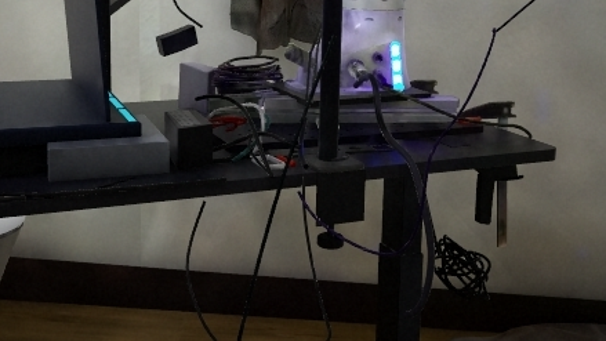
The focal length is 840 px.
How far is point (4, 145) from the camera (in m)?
1.099
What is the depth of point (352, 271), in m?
2.344
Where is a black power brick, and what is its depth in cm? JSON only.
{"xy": [187, 131], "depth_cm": 115.3}
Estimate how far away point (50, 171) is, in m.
1.088
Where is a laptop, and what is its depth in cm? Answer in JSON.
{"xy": [68, 109], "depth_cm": 123.1}
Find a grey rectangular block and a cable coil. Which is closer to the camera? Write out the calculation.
Grey rectangular block: at (62, 166), depth ≈ 109.2 cm
Cable coil: at (228, 73), depth ≈ 145.0 cm
Depths: 109.2 < 145.0
Closer: grey rectangular block
